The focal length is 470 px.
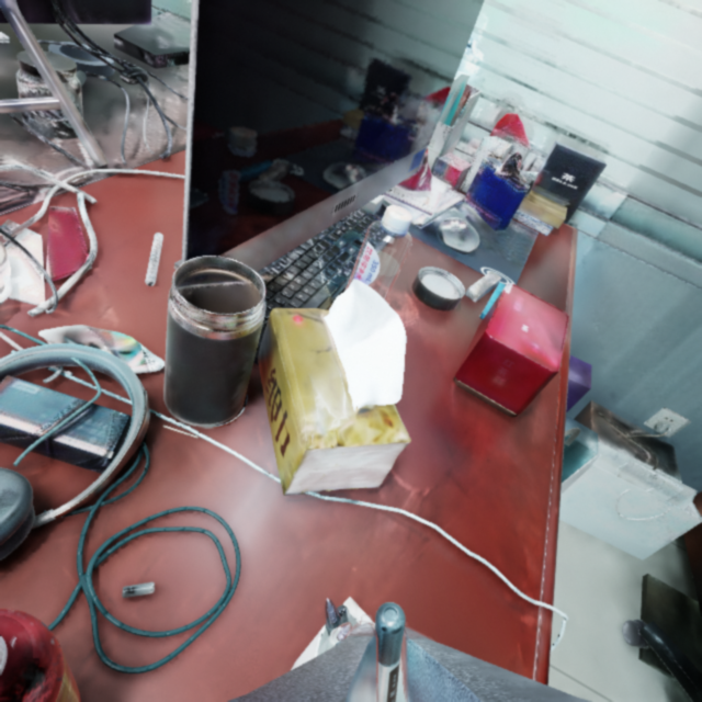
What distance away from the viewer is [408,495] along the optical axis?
0.476m

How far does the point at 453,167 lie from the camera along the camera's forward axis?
40.20 inches

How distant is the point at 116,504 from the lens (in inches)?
15.15

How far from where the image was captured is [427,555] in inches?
17.16

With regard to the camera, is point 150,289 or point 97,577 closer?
point 97,577

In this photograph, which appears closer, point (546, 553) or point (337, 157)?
point (546, 553)

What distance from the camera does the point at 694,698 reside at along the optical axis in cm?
105.5

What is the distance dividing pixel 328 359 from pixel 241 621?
0.226 meters

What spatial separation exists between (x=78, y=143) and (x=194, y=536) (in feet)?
2.247

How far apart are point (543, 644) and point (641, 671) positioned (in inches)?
41.80

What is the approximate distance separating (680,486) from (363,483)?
1.269 meters

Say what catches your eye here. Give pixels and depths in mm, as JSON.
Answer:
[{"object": "red box", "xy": [534, 346], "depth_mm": 570}, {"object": "gold tissue pack", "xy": [296, 416], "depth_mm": 400}, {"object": "dark grey headphones", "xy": [12, 486], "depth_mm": 327}, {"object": "black thermos", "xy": [214, 362], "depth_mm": 395}]

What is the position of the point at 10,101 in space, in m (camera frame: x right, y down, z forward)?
(-0.475, -0.348, 0.650)

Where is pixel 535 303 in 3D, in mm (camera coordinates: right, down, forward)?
(256, -66, 646)

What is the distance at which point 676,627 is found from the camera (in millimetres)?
1242

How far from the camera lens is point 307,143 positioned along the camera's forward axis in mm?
485

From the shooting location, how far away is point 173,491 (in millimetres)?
406

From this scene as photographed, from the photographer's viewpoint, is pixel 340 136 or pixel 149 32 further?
pixel 149 32
